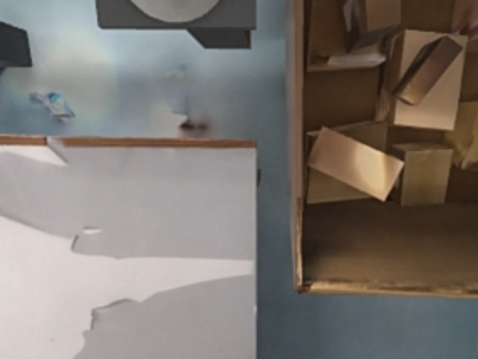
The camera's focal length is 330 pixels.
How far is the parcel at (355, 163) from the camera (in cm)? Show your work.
True size ≈ 17.6 cm
Edges: (313, 144), (393, 181)
Apparent size = √((393 − 313)² + (181 − 144)²) = 88 px
Depth = focal length × true size ÷ apparent size = 330 × 17.6 ÷ 88 = 66.0 cm
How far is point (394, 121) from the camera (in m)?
0.778
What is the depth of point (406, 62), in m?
0.746
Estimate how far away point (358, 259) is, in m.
0.542
